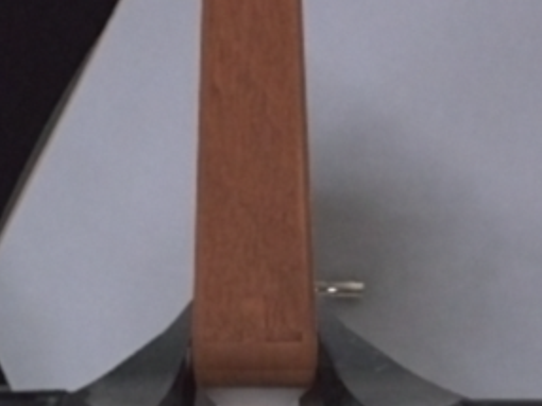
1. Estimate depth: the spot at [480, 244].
8.6 in.
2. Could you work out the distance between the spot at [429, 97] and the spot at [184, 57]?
6.5 in.
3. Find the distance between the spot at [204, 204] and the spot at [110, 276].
11.0 in.
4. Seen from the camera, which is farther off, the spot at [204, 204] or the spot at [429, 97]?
The spot at [429, 97].
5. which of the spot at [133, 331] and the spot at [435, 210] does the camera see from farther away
The spot at [133, 331].
